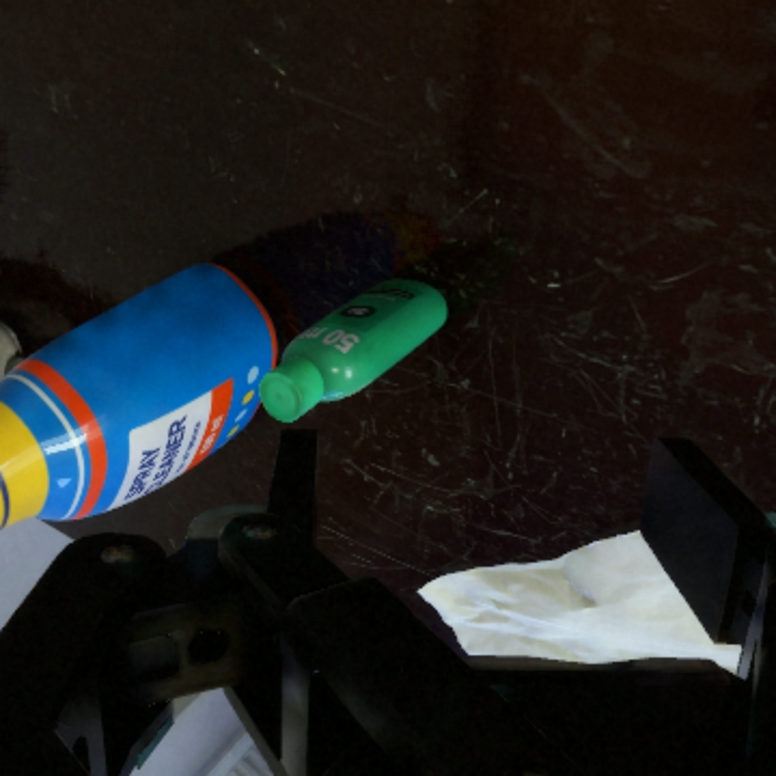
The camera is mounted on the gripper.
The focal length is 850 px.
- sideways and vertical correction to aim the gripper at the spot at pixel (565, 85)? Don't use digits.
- Fifty-seven millimetres to the right, seventy-one millimetres up
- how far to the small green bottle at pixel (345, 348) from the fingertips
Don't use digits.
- One hundred sixty-nine millimetres
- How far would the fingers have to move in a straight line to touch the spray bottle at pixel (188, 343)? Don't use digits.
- Two hundred fifty-four millimetres
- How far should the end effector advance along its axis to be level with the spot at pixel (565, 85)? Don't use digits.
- One hundred seventy-three millimetres
